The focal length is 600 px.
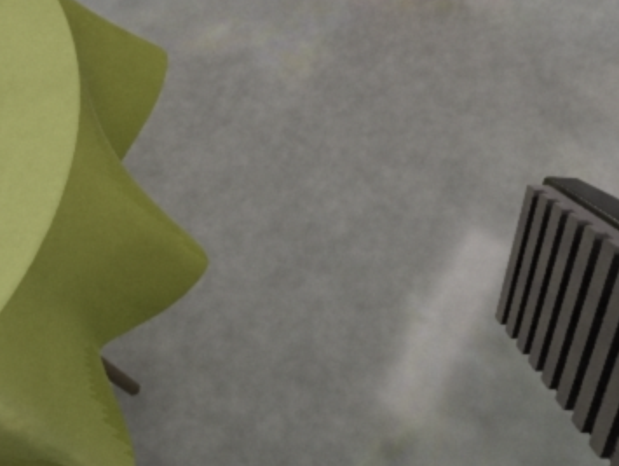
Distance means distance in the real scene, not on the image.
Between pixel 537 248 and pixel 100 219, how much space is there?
0.42 meters

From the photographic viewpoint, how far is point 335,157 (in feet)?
4.28

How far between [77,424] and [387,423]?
27.92 inches

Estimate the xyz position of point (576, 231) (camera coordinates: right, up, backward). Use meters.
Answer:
(0.032, 0.000, -0.077)

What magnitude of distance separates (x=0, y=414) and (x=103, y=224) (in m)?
0.16

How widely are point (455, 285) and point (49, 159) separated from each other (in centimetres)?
91.9

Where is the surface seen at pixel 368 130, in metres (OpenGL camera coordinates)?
(0.123, 0.223, -1.344)

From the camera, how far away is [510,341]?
115.7cm

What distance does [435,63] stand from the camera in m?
1.44

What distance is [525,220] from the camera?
0.09m

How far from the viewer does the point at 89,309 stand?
0.50 meters

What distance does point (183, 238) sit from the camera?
21.86 inches

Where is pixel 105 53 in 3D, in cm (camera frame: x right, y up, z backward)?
(-18.9, 16.5, -54.0)

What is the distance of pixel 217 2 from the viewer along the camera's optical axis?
147.7cm

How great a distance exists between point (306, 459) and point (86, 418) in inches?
24.55

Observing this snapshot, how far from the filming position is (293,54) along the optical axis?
142.2 centimetres

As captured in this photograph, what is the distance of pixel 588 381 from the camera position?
7.2 centimetres

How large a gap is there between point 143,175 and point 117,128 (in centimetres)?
68.3
